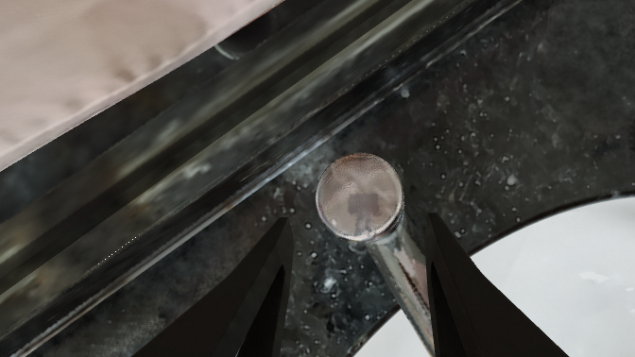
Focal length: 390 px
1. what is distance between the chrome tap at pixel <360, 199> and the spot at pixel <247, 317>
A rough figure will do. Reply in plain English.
Just about 6 cm.
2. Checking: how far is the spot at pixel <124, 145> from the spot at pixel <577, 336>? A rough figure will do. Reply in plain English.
39 cm
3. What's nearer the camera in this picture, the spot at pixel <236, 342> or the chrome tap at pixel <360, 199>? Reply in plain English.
The spot at pixel <236, 342> is closer.
